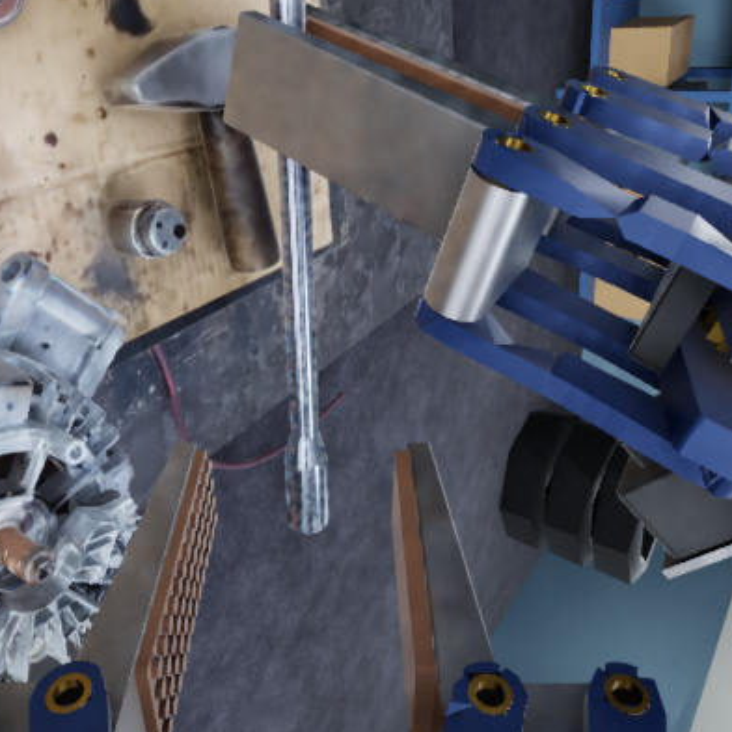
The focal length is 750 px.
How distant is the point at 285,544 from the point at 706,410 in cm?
187.2

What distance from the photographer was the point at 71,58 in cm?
38.2

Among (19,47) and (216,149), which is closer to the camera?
(19,47)

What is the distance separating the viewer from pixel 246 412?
163.4 cm

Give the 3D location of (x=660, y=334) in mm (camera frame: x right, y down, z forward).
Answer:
(43, -5, 111)

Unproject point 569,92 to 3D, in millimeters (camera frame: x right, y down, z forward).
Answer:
(36, -49, 132)

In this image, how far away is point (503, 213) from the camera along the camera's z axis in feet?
0.33

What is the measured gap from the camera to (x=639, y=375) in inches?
4.78

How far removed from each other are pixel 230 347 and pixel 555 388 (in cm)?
146.5

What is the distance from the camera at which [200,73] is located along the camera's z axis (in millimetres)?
410

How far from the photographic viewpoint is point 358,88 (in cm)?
12.6

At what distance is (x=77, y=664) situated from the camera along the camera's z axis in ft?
0.35

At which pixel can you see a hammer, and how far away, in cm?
[202, 88], 41.3 cm

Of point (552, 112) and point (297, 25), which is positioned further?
point (297, 25)

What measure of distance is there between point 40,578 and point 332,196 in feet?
1.35

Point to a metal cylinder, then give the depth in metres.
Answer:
(151, 216), 0.409 metres

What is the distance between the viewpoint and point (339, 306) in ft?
6.04

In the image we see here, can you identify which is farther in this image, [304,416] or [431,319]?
[304,416]

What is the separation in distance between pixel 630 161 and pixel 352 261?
5.751 feet
